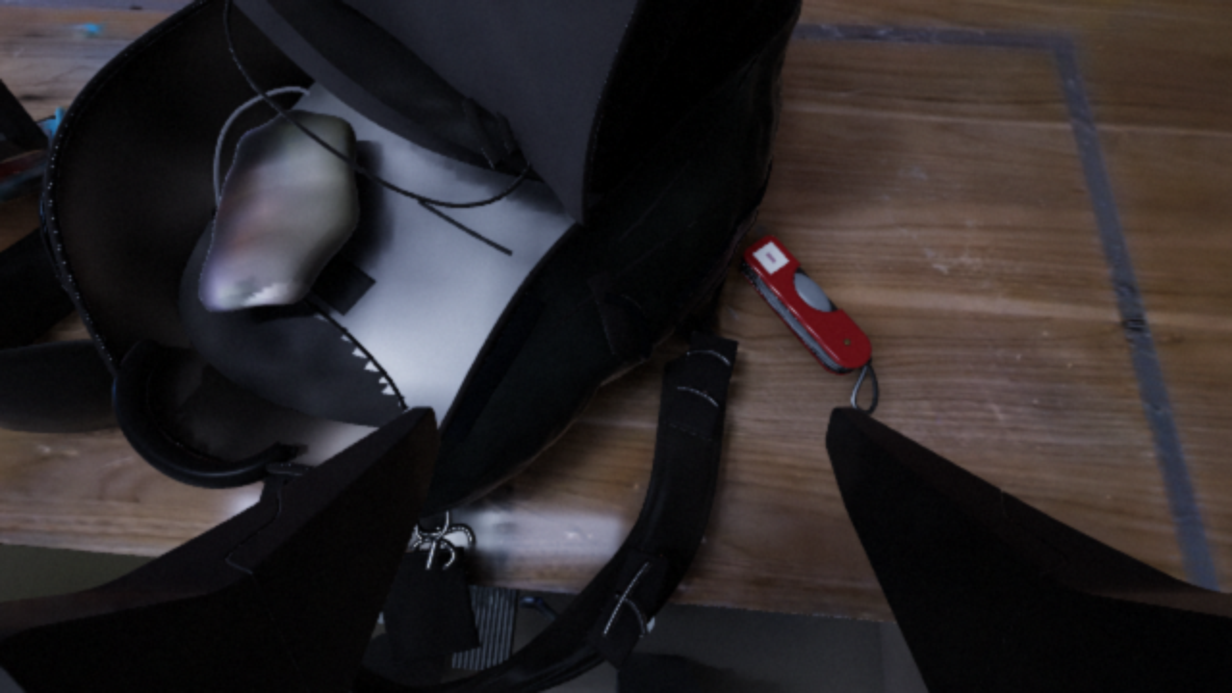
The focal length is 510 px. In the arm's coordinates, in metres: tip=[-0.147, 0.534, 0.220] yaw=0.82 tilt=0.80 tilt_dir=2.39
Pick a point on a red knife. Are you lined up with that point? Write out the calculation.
Red knife: pixel (830, 347)
Going straight down, the gripper lands at: (620, 484)
Gap right in the picture: about 0.143 m
Gap up in the picture: about 0.090 m
Picture right, in the arm's axes = (cos(yaw), sin(yaw)) = (cos(0.82), sin(0.82)) = (0.682, 0.731)
Picture up, in the arm's axes = (-sin(yaw), cos(yaw)) = (-0.731, 0.682)
Move = gap right * picture right + gap up * picture up = 0.143 * (0.682, 0.731) + 0.090 * (-0.731, 0.682) = (0.032, 0.166) m
Goal = tip + move = (-0.147, 0.534) + (0.032, 0.166) = (-0.115, 0.700) m
Length of the move = sqrt(0.032^2 + 0.166^2) = 0.169 m
Lined up (within 0.02 m)? 0.169 >= 0.02, so no
